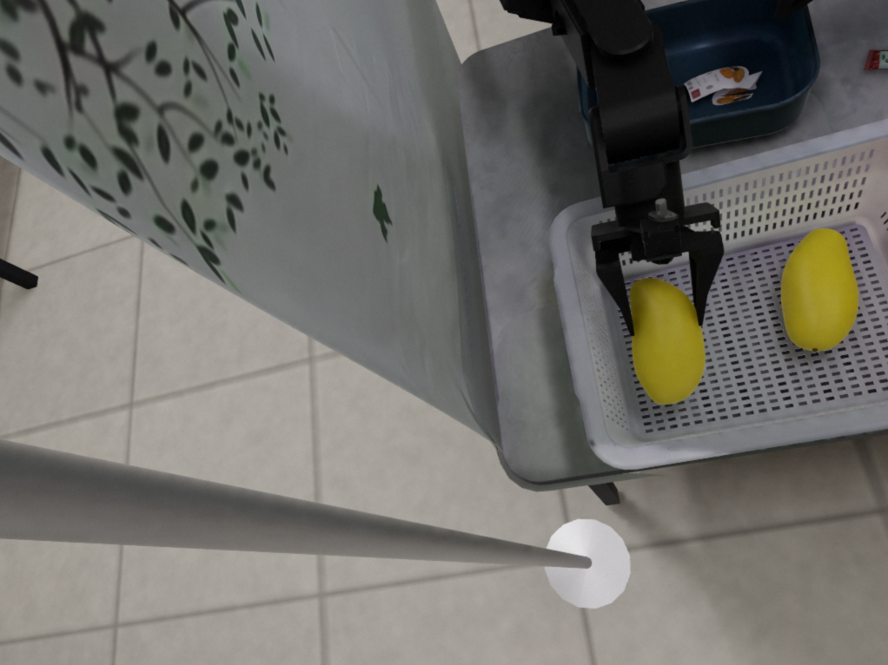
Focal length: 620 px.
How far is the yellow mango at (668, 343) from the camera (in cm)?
56.5
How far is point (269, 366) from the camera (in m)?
1.704
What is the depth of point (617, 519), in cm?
130.7
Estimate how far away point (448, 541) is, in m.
0.439
